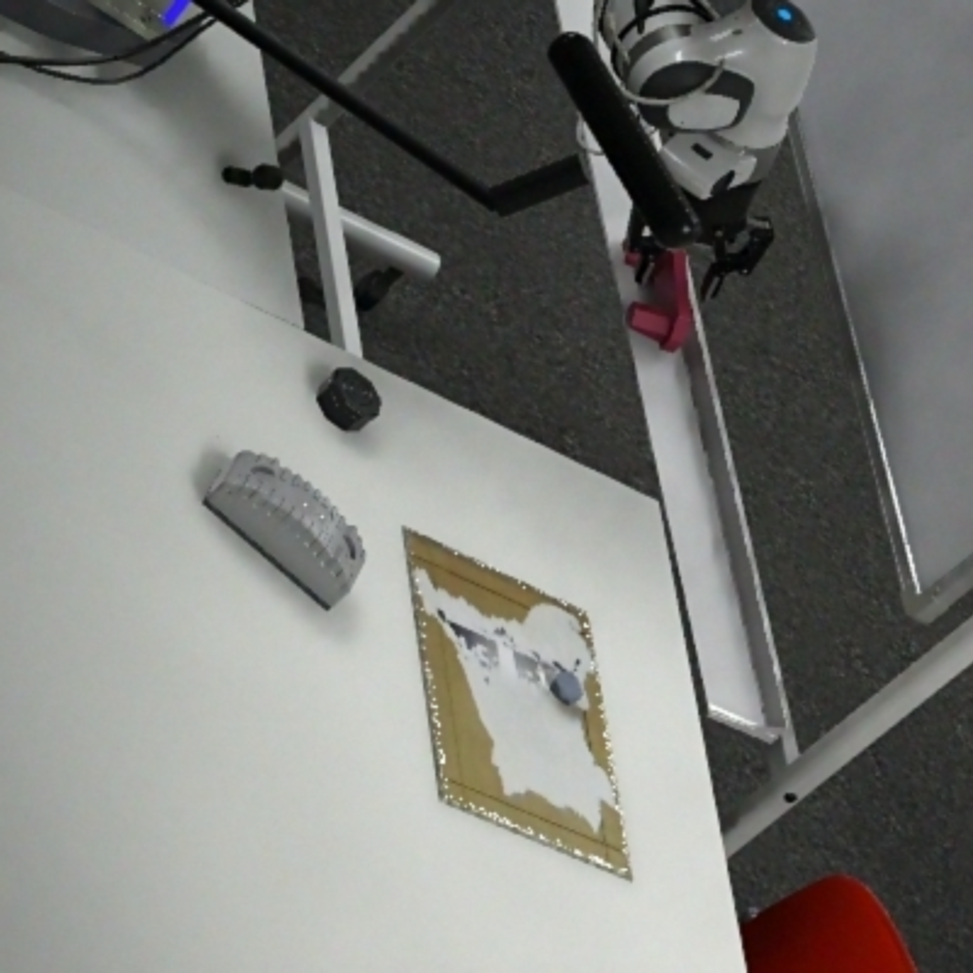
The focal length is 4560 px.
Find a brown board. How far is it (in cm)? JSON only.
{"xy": [514, 782], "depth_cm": 376.7}
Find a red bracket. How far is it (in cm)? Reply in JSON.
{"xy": [675, 273], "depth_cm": 449.4}
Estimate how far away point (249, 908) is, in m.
3.436
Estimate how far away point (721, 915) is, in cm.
387.0
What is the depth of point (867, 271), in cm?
432.4
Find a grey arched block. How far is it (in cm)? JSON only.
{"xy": [288, 543], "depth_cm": 370.1}
